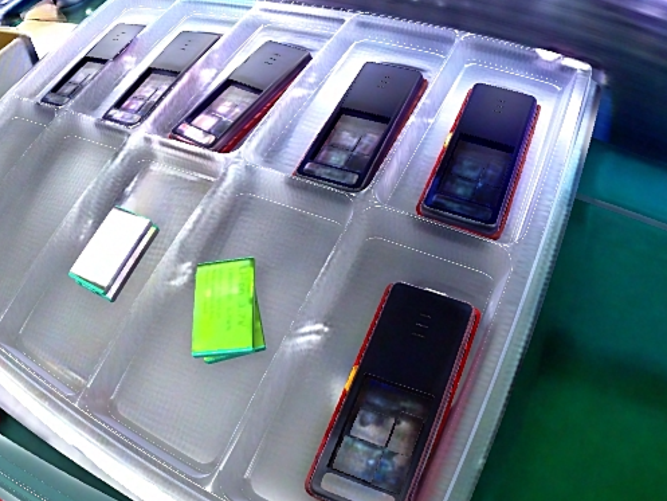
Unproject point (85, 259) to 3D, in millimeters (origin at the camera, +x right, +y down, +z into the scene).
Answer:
(-159, 4, 311)

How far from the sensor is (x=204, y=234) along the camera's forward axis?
0.316 metres

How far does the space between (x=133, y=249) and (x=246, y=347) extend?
105mm

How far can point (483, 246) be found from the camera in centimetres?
27.1

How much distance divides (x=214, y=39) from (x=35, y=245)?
0.712ft

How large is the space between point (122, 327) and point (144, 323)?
15 millimetres

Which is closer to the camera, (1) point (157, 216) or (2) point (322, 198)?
(2) point (322, 198)

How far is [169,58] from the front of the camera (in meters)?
0.407

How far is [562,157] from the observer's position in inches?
11.48

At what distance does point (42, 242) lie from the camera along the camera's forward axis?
34.0 cm

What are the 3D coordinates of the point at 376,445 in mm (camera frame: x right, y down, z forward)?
(19, 92, 236)

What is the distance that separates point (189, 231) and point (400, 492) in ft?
0.617

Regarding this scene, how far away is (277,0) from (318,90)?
120 mm

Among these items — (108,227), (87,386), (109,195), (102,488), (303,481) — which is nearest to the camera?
(303,481)

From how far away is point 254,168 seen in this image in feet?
1.051

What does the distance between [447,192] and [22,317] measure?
0.283 m

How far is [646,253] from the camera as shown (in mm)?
366

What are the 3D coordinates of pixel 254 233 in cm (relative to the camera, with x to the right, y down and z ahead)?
(-4.8, -1.1, 31.6)

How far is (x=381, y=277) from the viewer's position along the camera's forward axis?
0.947 feet

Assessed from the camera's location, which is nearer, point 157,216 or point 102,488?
point 102,488

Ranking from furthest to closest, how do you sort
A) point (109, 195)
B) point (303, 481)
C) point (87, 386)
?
point (109, 195) → point (87, 386) → point (303, 481)

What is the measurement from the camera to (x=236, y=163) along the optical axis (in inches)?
12.74

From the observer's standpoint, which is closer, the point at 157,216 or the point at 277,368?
the point at 277,368
